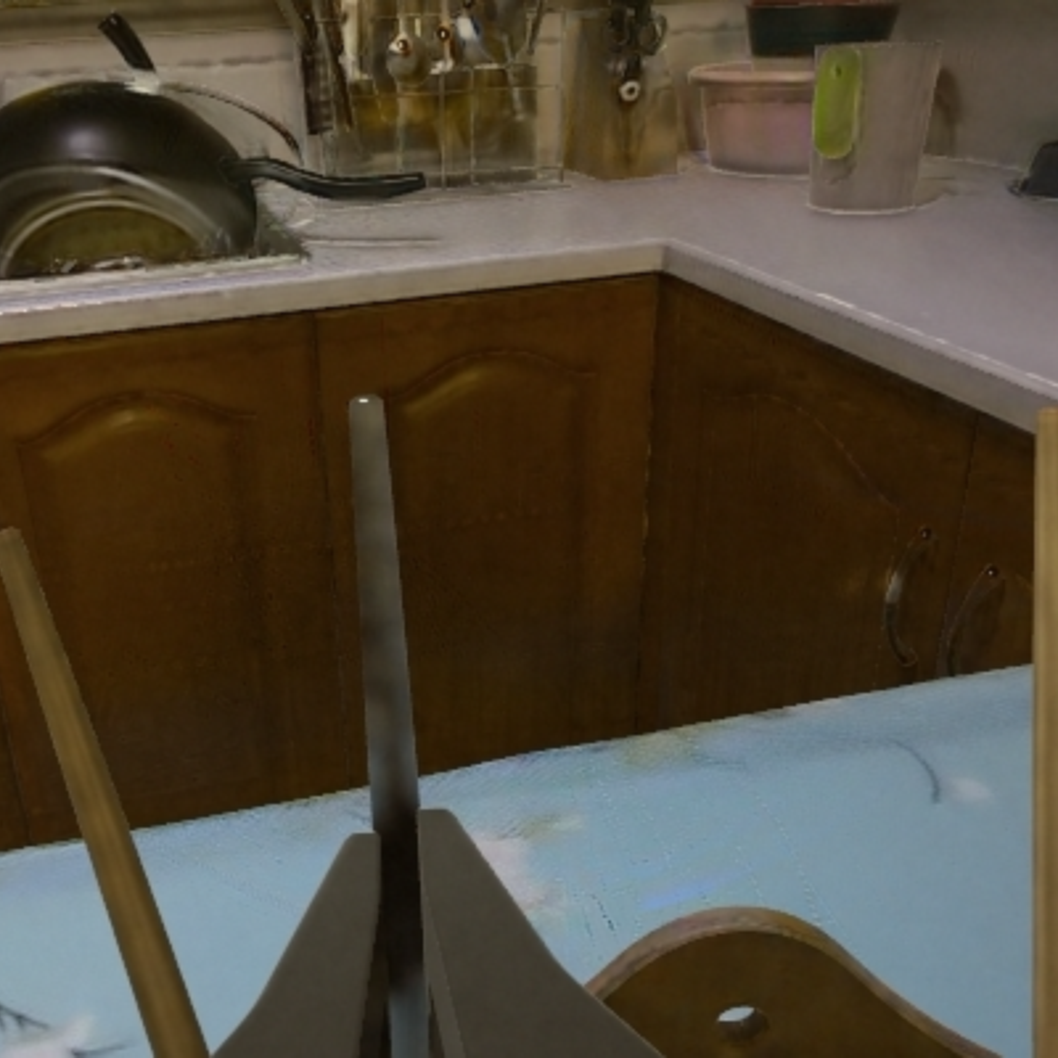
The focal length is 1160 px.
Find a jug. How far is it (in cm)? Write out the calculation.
Pixel: (871, 117)
Opposite edges: (871, 211), (879, 42)
Size in pixels = sqrt((879 - 871)^2 + (211 - 42)^2) = 169 px
True size ≈ 16.6 cm
Depth = focal length * true size / size in pixels = 1160 * 16.6 / 169 = 113.9 cm
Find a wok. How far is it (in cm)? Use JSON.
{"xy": [19, 204], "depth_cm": 111.1}
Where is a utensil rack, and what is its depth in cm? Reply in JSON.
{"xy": [437, 107], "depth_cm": 144.4}
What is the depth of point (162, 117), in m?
1.166
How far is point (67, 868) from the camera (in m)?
0.437
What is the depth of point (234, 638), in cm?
124.0
